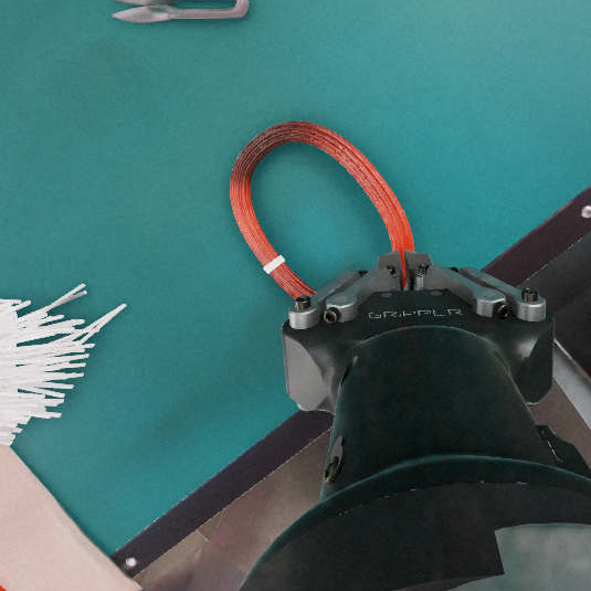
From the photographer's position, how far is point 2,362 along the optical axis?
1.095 ft

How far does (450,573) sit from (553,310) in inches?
17.34

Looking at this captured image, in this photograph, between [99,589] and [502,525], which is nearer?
[502,525]

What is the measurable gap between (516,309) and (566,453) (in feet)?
0.185

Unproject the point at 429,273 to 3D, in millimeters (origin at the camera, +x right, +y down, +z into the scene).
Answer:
(63, -11, 144)

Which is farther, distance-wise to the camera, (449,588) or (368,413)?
(368,413)

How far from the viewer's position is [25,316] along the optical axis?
0.331 metres

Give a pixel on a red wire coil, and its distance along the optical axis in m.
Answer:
(394, 223), 0.209 m

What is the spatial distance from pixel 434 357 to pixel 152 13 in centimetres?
27.9

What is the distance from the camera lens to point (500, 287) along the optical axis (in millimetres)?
113

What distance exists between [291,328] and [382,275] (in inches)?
1.83

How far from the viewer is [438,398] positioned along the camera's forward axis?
0.219ft

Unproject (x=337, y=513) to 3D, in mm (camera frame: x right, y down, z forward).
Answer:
(7, 23, 47)

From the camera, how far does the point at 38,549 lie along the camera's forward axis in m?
0.441

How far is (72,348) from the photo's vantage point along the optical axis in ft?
1.074

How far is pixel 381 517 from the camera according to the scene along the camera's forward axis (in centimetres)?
4.2

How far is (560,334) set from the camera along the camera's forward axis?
0.324 metres

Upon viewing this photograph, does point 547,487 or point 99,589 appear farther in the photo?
point 99,589
